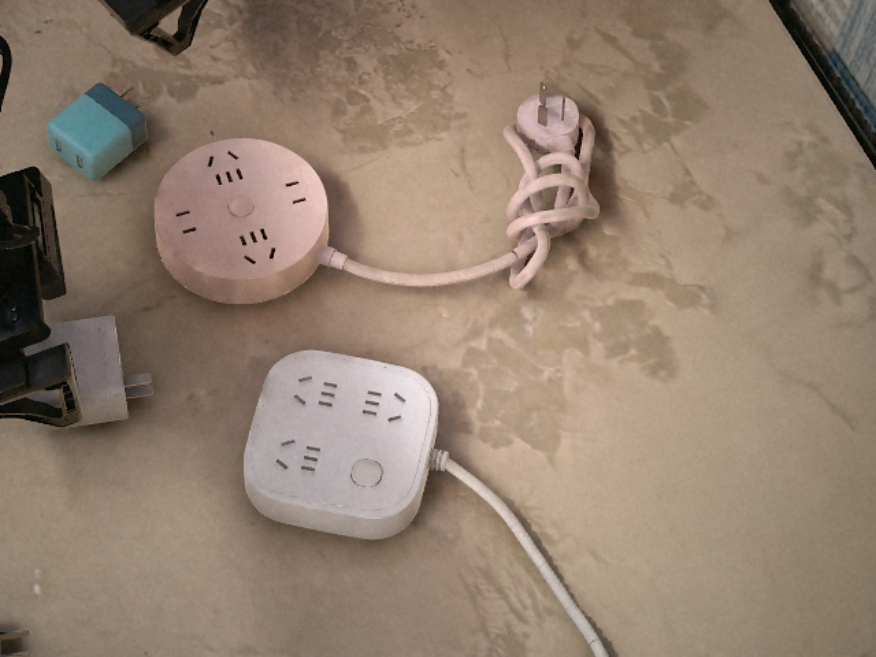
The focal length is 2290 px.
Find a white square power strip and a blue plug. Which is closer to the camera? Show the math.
White square power strip: at (364, 485), depth ≈ 123.0 cm
Blue plug: at (103, 133), depth ≈ 135.6 cm
Compare the depths: 123.0 < 135.6
Answer: white square power strip
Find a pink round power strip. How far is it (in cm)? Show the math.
Location: (244, 197)
Edges: (157, 250), (325, 191)
Size in pixels = √((325 − 157)² + (250 − 191)²) = 178 px
Real size ≈ 10.3 cm
Depth = focal length × real size / size in pixels = 2290 × 10.3 / 178 = 132.5 cm
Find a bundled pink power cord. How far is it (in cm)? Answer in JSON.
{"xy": [544, 117], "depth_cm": 136.6}
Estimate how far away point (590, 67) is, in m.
1.430
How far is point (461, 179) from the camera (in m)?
1.379
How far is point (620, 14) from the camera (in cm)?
145.4
